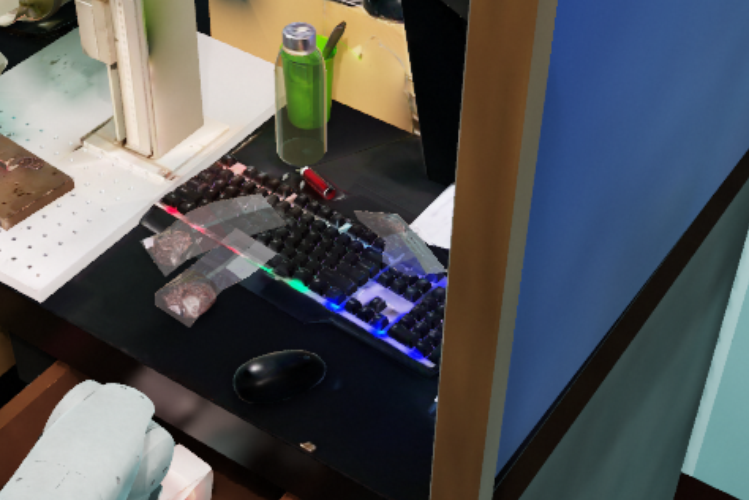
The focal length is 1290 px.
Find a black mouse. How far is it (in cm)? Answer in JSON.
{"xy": [269, 375], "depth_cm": 134.9}
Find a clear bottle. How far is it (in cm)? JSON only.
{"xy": [297, 113], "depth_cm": 160.9}
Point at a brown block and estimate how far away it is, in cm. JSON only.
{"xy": [27, 195], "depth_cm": 156.0}
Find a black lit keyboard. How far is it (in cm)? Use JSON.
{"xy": [338, 271], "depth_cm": 149.0}
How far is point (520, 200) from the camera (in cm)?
91.6
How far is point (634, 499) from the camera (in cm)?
186.5
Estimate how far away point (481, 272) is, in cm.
96.1
